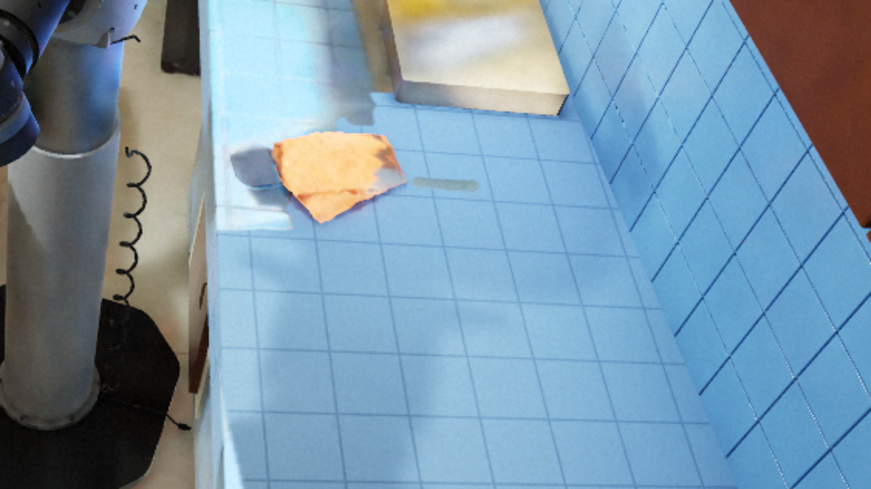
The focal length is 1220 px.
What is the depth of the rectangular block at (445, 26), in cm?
234.8
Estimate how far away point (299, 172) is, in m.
2.02
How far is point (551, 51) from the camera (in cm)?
230.5
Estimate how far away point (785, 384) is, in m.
1.69
